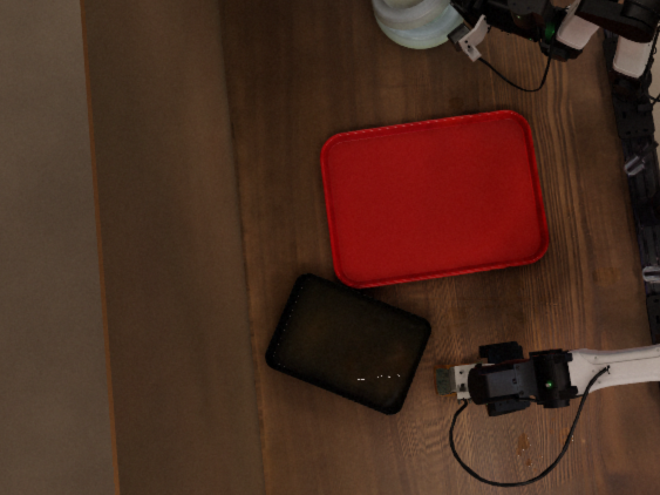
[request] How wide should I open the fingers to get around the black tray at (315, 352) (m)? No need to be exact.
[reply] 0.2
[request] What is the width of the red tray at (373, 189) (m)? No need to be exact.
[reply] 0.4
[request] Roughly how long would you say the black tray at (315, 352) is (m)? No need to be exact.
[reply] 0.3
[request] If you stretched a string from the red tray at (373, 189) straight to the black tray at (315, 352), how long would it be (m)? No need to be exact.
[reply] 0.3
